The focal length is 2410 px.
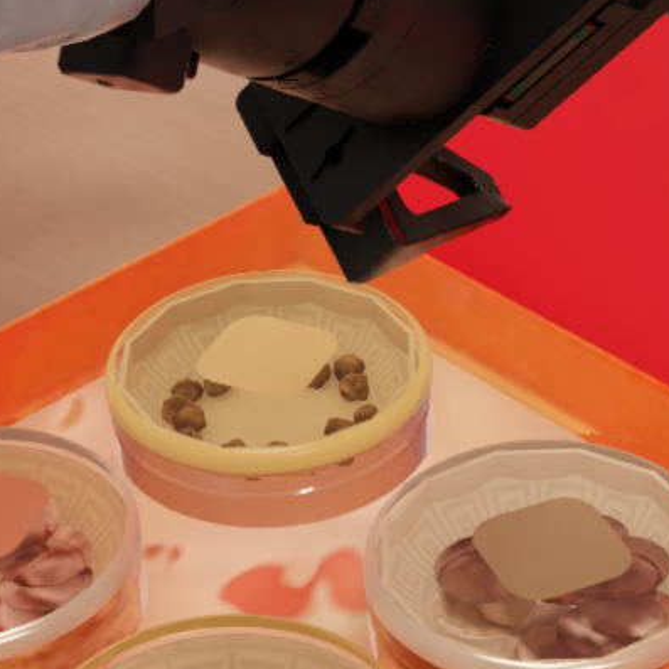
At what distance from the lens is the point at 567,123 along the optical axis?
815 millimetres

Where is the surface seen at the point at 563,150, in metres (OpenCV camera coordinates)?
(0.078, -0.063, 0.822)

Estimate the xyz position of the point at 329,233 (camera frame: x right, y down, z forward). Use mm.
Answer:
(-1, -27, 655)

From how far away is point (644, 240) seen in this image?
81.4cm

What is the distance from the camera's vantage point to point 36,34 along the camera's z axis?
1.360ft

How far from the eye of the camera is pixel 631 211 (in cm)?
81.2

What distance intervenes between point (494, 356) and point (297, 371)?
0.249 ft

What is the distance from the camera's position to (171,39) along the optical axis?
528mm

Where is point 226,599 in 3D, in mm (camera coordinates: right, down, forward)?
(-35, 85, 776)

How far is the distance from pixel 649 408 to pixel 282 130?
0.717 feet

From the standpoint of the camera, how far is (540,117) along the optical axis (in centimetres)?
61.4

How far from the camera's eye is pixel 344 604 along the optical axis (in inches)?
30.35

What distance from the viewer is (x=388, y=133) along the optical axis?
612 millimetres

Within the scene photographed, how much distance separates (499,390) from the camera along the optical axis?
0.861 metres
